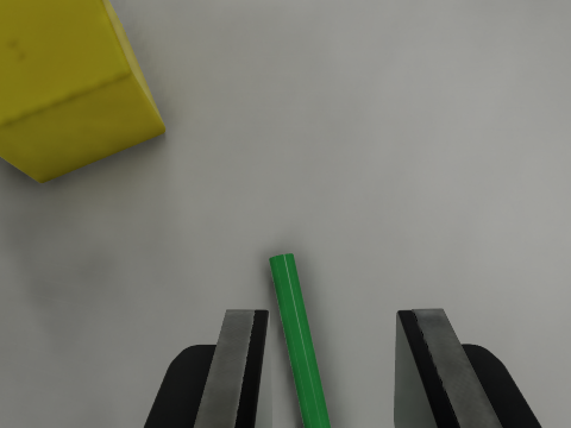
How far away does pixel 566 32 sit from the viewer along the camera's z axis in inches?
9.12

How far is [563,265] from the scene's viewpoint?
0.693ft

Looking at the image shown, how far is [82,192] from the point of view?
0.22m

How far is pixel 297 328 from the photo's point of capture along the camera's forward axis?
0.659 feet

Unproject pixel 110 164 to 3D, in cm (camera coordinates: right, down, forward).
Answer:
(-6.4, -1.8, 22.4)

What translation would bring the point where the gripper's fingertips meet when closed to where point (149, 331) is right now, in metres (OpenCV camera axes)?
(-0.053, 0.014, 0.110)

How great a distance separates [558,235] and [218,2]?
154 mm

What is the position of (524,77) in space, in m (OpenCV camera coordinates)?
(0.090, -0.051, 0.228)

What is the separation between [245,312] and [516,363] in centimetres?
14.2

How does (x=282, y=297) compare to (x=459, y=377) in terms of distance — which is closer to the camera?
(x=459, y=377)

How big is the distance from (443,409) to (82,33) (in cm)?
15.5

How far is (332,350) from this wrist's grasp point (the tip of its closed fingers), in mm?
109

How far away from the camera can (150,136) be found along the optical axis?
222mm

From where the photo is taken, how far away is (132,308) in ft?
0.69

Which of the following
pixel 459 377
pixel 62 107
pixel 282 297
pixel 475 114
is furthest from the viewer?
pixel 475 114

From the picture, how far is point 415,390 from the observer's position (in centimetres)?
8.0

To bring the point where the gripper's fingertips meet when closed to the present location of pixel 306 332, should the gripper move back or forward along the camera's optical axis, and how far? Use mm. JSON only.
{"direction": "forward", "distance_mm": 102}

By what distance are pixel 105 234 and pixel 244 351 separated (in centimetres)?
14.8

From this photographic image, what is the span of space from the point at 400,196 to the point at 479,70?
59mm

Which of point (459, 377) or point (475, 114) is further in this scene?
point (475, 114)

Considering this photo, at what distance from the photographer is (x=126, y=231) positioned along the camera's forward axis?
0.22 m

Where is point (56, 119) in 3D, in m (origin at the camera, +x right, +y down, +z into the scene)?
(-0.068, -0.028, 0.185)

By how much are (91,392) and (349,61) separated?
0.490ft

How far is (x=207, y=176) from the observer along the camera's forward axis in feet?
0.73

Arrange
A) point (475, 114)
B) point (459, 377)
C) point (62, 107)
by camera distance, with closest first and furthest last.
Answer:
point (459, 377) < point (62, 107) < point (475, 114)

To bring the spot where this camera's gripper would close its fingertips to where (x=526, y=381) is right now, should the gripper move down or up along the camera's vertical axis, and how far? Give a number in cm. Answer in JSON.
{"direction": "down", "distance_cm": 3.0}

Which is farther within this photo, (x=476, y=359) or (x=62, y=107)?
(x=62, y=107)
